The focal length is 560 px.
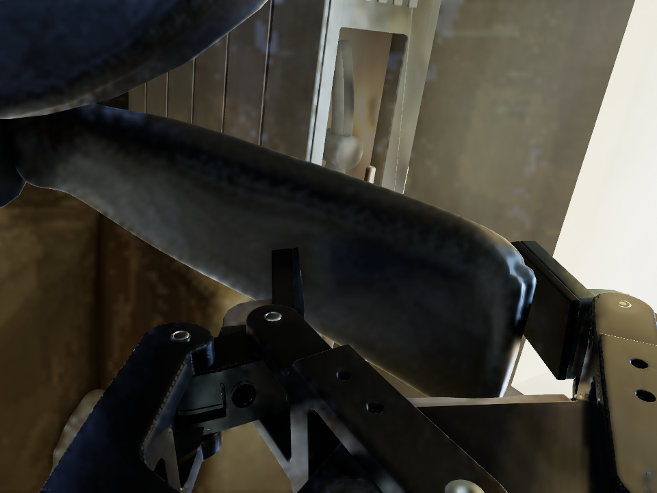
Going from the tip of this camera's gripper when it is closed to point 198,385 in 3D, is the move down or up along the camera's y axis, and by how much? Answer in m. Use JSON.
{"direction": "down", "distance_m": 0.021}

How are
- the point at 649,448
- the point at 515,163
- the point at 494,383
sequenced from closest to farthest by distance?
1. the point at 649,448
2. the point at 494,383
3. the point at 515,163

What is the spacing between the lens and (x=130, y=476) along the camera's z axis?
3.04 inches

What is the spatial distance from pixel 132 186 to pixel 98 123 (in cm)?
3.1

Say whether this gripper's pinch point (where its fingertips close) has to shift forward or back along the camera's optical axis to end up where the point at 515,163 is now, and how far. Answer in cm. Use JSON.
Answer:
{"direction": "forward", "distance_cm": 30.1}

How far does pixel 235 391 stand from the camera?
120mm

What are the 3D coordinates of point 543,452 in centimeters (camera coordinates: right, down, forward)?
(3.2, 3.1, 8.7)

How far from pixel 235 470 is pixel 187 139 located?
1.104 ft

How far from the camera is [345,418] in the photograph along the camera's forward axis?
3.31 inches

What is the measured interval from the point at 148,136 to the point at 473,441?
0.15m

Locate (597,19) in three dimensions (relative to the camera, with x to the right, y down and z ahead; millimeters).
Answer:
(188, -159, 408)

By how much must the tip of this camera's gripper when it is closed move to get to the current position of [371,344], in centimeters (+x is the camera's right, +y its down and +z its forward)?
(-0.8, 2.1, -0.6)

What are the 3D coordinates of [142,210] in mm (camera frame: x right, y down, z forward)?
(-71, -14, 211)

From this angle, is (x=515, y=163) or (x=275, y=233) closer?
(x=275, y=233)

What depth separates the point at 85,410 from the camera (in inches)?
23.51

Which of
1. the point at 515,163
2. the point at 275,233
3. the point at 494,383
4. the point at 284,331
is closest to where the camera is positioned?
the point at 284,331

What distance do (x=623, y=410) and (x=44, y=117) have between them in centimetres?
23.8

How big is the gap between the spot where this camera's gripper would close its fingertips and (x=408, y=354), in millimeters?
27

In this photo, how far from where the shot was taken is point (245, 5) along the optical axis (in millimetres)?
112

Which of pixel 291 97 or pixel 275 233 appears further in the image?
pixel 291 97

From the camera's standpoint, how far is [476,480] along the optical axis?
2.91 inches

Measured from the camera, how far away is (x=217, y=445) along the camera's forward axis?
11.8cm

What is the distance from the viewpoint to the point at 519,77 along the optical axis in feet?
1.51

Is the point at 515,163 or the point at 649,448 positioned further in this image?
the point at 515,163

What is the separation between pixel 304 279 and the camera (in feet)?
0.57

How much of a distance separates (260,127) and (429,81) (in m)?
0.17
